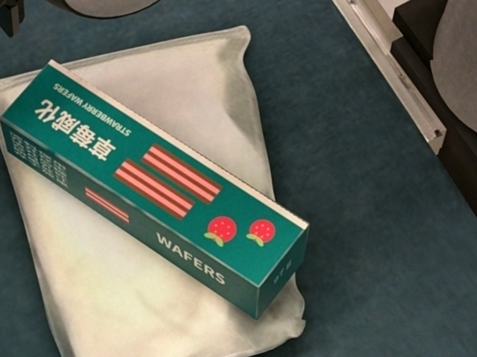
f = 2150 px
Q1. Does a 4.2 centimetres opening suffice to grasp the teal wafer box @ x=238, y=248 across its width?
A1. no

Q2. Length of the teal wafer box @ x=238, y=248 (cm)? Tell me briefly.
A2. Around 22 centimetres, longest side.

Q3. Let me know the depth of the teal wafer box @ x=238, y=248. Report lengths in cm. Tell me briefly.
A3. 139 centimetres, roughly.

